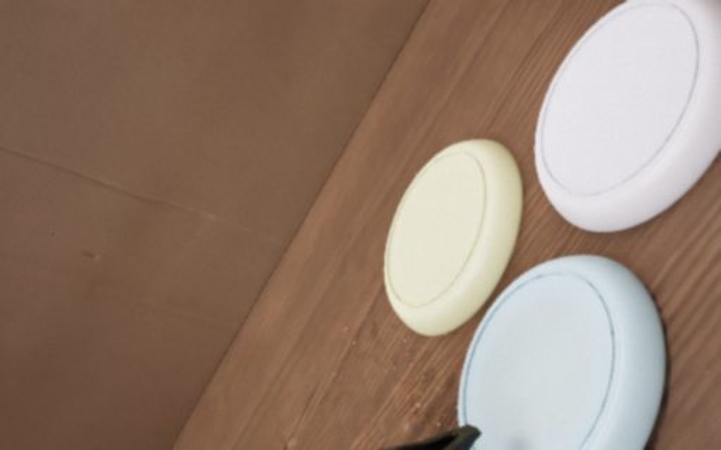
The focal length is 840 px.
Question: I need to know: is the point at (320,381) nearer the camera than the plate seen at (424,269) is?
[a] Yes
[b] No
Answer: b

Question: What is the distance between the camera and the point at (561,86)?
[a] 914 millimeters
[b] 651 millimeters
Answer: b

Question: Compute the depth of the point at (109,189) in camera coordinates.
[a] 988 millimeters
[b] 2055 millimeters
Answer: a

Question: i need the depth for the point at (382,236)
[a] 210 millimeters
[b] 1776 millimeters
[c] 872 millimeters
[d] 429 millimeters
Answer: c

